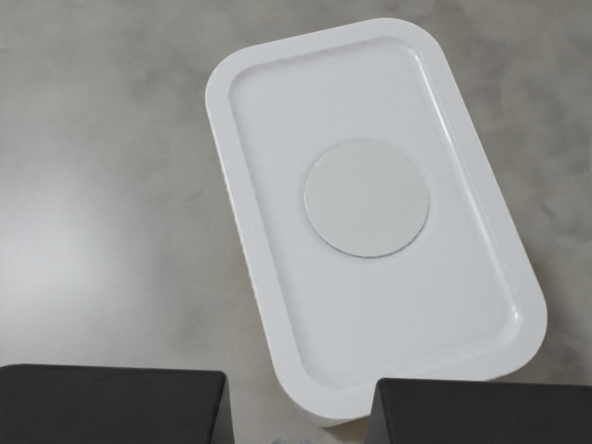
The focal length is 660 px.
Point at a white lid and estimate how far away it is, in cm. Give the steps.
Location: (399, 170)
Opposite edges: (242, 249), (495, 180)
Apparent size = sqrt((495 - 242)**2 + (249 - 180)**2) = 262 px
Physical size ~ 10.5 cm
Depth = focal length * physical size / apparent size = 660 * 10.5 / 262 = 26.5 cm
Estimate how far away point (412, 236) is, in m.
0.257
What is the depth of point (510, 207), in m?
0.435
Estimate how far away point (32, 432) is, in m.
0.046
